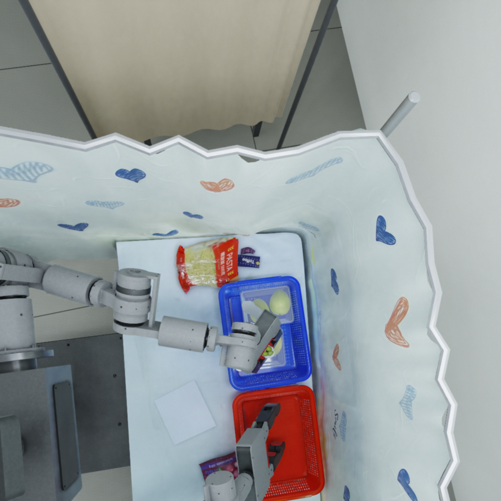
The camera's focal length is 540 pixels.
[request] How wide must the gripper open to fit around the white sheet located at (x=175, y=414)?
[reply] 0.15 metres
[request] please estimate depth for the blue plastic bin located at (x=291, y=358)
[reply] 1.86 metres
